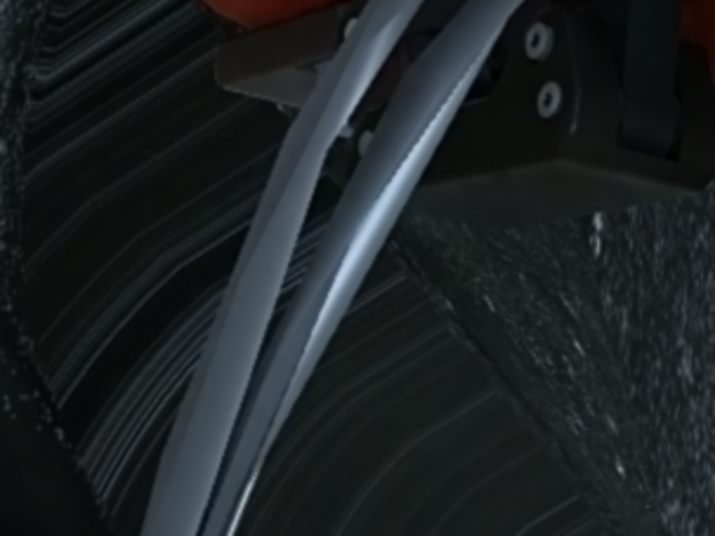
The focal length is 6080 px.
Input: What's the additional depth of point x=333, y=355 compared with point x=291, y=173 (cm)? Digits only.
Output: 60.6
Input: Identify whichever of point x=340, y=249 and point x=574, y=301 lies farther from the camera.
Output: point x=574, y=301
Input: I'd like the distance from the camera to point x=3, y=527. Use cm. Digits only.
Output: 105.0
